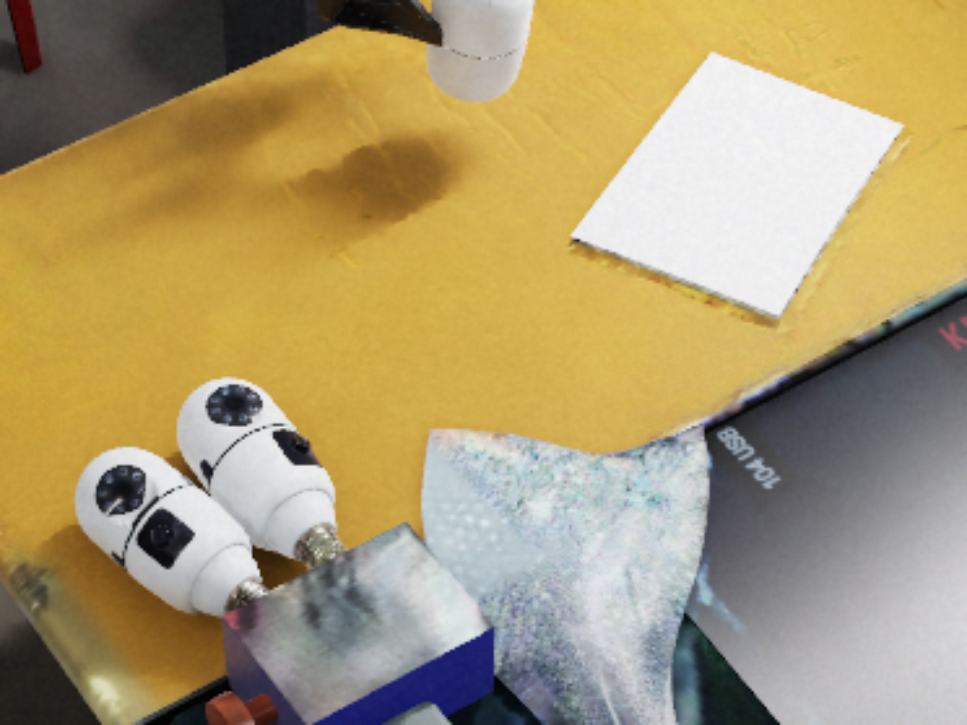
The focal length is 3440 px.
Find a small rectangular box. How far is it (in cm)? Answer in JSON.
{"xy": [425, 627], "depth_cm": 206.2}
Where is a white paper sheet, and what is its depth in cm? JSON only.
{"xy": [700, 206], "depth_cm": 236.6}
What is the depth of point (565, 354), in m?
2.285
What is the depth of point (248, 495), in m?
2.139
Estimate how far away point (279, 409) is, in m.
2.261
